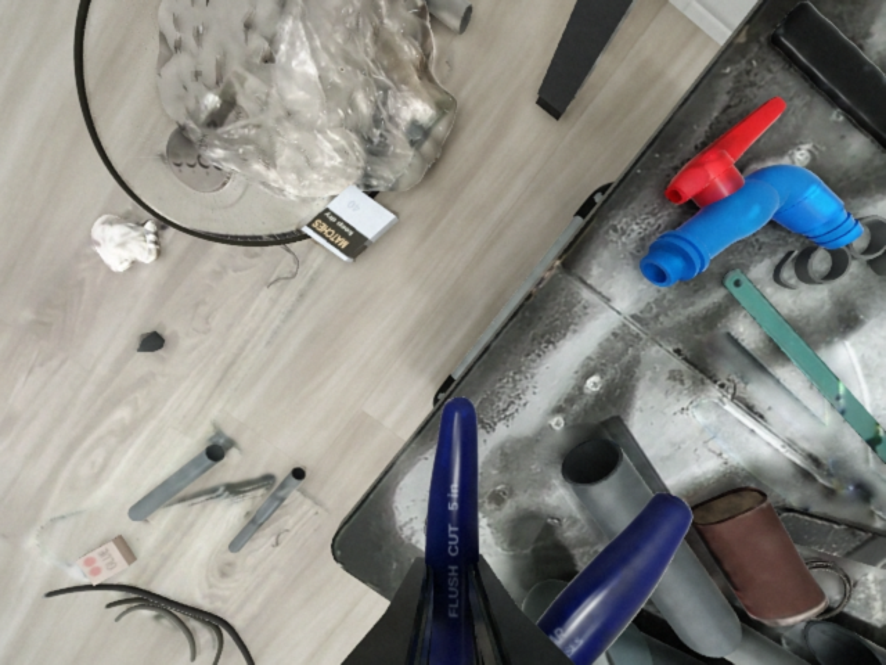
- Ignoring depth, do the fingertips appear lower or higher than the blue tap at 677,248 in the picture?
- Lower.
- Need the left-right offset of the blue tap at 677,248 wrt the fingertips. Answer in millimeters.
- 108 mm to the right.
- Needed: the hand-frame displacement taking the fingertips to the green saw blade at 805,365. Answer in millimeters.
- 199 mm to the right / 66 mm up / 63 mm forward.
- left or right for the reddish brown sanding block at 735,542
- Right.
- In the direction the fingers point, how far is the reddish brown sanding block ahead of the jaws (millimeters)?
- 59 mm.
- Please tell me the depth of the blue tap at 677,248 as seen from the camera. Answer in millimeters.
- 139 mm.
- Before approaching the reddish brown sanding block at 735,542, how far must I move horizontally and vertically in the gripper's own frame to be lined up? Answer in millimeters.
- 160 mm to the right / 33 mm down.
